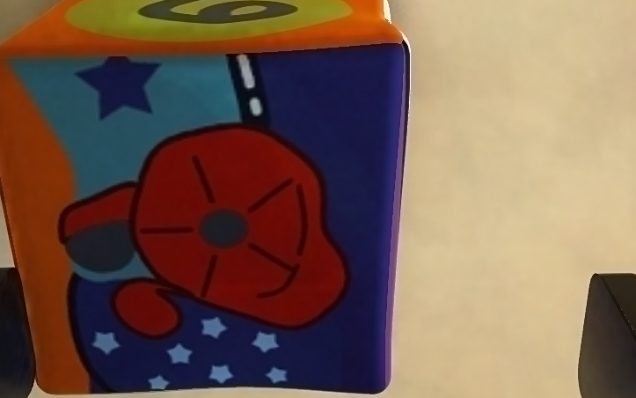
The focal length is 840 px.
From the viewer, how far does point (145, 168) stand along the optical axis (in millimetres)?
161

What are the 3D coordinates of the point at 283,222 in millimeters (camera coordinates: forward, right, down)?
(166, -7, 5)

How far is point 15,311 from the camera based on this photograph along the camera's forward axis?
0.413ft

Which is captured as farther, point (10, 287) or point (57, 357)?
point (57, 357)

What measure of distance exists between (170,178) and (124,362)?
0.150 feet

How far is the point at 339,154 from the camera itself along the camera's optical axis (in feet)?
0.526

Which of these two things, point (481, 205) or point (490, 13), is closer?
point (490, 13)

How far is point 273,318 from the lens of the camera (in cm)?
17.6

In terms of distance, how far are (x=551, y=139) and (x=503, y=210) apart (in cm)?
2.6

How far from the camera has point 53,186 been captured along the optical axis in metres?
0.164

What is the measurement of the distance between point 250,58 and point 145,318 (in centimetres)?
6.0

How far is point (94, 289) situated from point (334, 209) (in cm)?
5.3

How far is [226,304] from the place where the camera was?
0.174 meters

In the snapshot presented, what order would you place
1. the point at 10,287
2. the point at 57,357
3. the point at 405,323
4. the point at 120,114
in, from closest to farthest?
1. the point at 10,287
2. the point at 120,114
3. the point at 57,357
4. the point at 405,323

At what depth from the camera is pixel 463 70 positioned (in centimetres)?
23.3

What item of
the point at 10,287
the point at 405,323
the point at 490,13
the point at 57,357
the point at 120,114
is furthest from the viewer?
the point at 405,323

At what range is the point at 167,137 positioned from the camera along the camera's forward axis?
15.8 cm

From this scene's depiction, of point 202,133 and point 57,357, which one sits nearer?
point 202,133

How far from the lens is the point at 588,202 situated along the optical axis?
0.251 m

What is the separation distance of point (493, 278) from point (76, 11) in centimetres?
15.0

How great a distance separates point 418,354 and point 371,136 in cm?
13.4

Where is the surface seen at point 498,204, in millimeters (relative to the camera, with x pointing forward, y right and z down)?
(252, 54, 2)

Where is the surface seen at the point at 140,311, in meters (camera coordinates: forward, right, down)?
(0.176, -0.037, 0.023)
